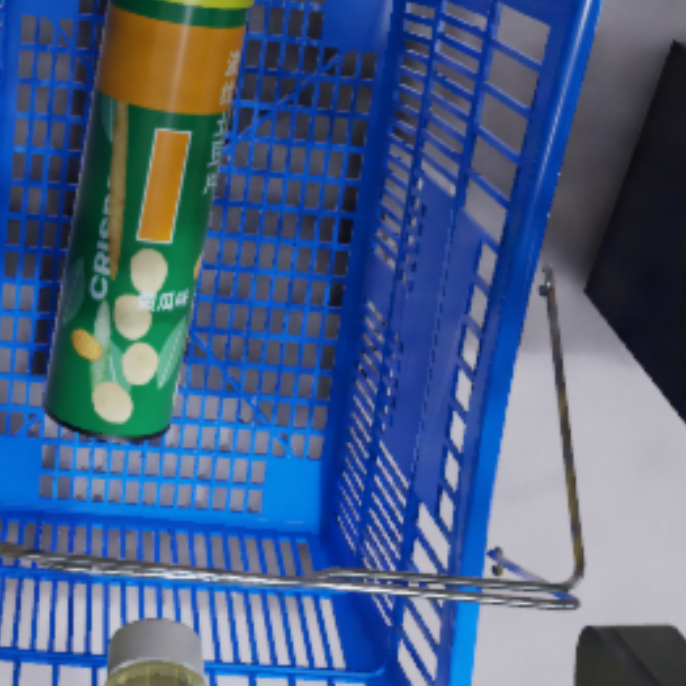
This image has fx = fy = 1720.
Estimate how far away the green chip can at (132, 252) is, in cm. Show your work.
Physical span ≈ 22.2 cm
Edge pixels: (97, 439), (179, 2)
Span in pixels = √((179 - 97)² + (439 - 2)²) = 445 px
Depth = focal length × physical span / span in pixels = 1720 × 22.2 / 445 = 85.8 cm
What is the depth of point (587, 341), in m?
0.927
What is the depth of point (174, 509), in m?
0.952
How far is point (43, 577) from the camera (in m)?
0.904
